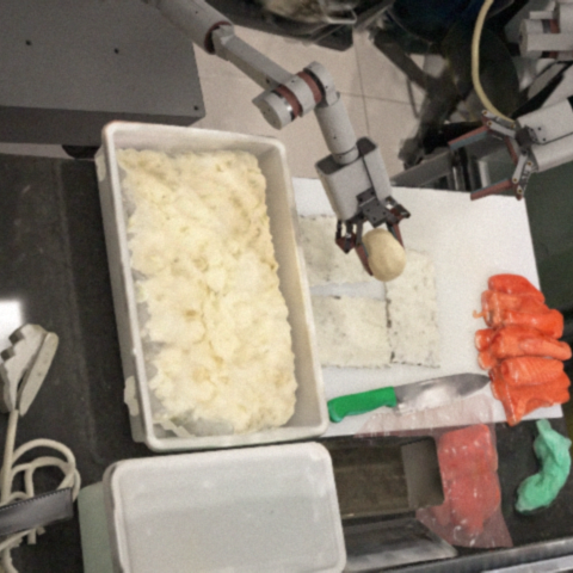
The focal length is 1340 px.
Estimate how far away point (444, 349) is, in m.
2.17
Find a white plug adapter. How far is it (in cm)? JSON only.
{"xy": [28, 352], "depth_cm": 163.5}
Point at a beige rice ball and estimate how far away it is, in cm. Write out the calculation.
Position in the image: (383, 253)
Opposite edges: (367, 258), (403, 248)
Apparent span = sqrt((403 - 367)^2 + (258 - 248)^2) = 37 px
Actual span: about 5.3 cm
Depth = focal length * actual span / apparent span = 1340 * 5.3 / 37 = 191.9 cm
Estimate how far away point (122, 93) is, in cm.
261.1
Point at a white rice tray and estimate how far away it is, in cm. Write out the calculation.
Position in the image: (302, 347)
Opposite edges: (189, 127), (233, 446)
Apparent span = sqrt((233 - 189)^2 + (446 - 127)^2) = 322 px
Actual span: about 44.1 cm
Depth = focal length * actual span / apparent span = 1340 * 44.1 / 322 = 183.5 cm
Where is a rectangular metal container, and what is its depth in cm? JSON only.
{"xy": [431, 484], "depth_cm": 200.0}
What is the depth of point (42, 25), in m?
2.52
